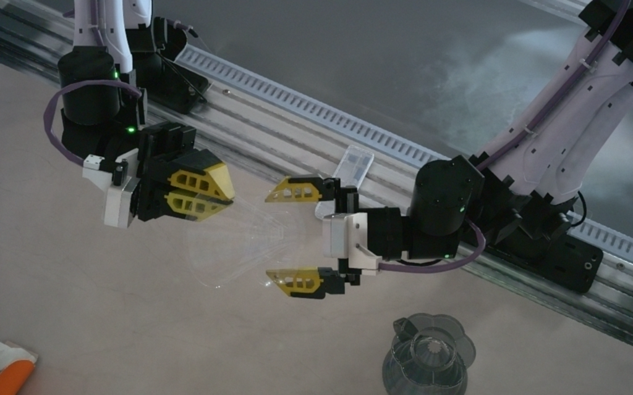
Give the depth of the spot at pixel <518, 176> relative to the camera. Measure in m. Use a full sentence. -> The spot at pixel <518, 176> sits 1.02 metres from the camera.
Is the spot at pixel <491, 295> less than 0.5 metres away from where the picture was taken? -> no
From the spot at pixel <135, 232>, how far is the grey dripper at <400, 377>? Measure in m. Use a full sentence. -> Measured point to point, the spot at pixel <135, 232> and the grey dripper at <400, 377> are 0.40 metres apart.
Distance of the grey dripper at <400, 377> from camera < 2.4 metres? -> yes
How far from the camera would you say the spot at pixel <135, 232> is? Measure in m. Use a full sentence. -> Seen from the camera, the spot at pixel <135, 232> lies at a depth of 1.29 metres.
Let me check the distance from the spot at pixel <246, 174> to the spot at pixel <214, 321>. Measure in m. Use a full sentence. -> The actual distance between the spot at pixel <246, 174> and the spot at pixel <214, 321> is close to 0.23 metres.
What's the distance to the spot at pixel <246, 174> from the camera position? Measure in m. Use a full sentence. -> From the viewpoint of this photo, the spot at pixel <246, 174> is 1.35 metres away.
